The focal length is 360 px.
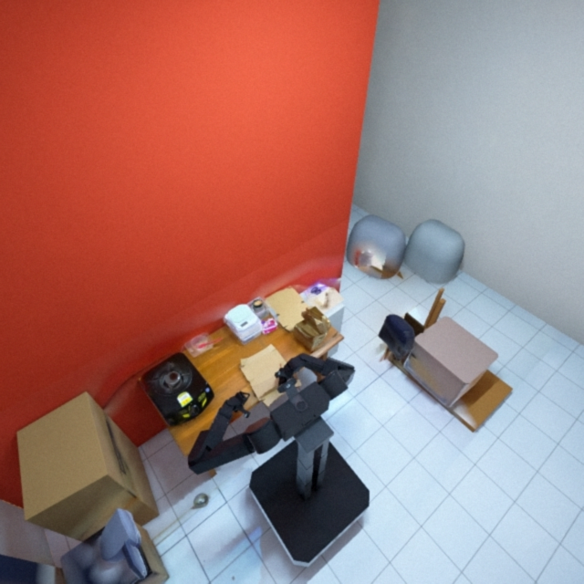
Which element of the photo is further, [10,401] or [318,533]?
[318,533]

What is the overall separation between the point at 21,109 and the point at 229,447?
1477 mm

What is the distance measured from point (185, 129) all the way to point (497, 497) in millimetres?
3001

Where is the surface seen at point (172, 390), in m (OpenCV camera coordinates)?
(-0.703, 0.574, 2.136)

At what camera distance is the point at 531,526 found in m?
2.42

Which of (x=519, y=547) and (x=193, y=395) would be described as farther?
(x=519, y=547)

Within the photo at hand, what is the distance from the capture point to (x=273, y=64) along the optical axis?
1.66 metres

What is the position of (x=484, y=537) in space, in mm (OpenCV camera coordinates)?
(1258, 1597, 2379)

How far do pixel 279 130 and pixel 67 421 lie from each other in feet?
6.27

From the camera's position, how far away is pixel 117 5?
46.56 inches

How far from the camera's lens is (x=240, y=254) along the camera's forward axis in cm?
225.5

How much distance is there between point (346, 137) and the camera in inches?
89.09

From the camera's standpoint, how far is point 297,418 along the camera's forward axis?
159.1 cm

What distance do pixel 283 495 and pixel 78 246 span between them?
6.154 feet

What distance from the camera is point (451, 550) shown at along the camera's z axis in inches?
91.74

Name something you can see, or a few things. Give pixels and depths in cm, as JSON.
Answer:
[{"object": "black gas stove", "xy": [188, 408], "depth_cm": 207.0}, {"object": "kitchen scale", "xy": [240, 315], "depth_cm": 242.4}, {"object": "brown carton", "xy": [76, 456], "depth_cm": 183.1}, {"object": "pinkish-grey box", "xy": [451, 370], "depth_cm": 264.5}]

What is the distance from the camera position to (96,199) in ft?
4.91

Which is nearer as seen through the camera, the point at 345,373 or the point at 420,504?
the point at 345,373
